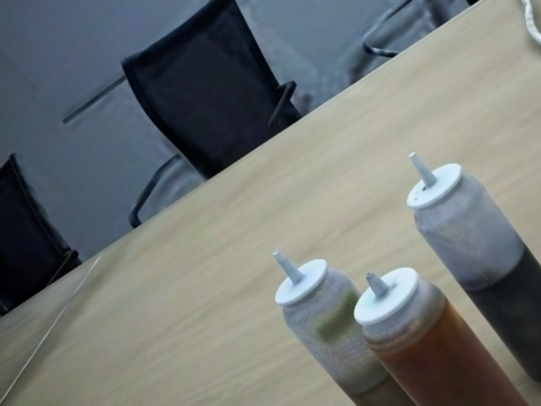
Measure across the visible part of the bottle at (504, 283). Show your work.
Actual span ≈ 4.8 cm
Endpoints: (475, 305), (537, 259)
Apparent span = √((537 − 475)² + (305 − 259)²) = 77 px
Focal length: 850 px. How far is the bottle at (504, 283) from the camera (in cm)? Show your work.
Distance = focal length × actual span / apparent span = 850 × 4.8 / 77 = 53.0 cm
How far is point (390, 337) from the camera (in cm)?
42.1
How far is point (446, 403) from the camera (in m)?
0.43
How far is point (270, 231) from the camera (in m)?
1.16
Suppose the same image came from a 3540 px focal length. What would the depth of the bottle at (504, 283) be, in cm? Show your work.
Distance = focal length × actual span / apparent span = 3540 × 4.8 / 77 = 220.7 cm
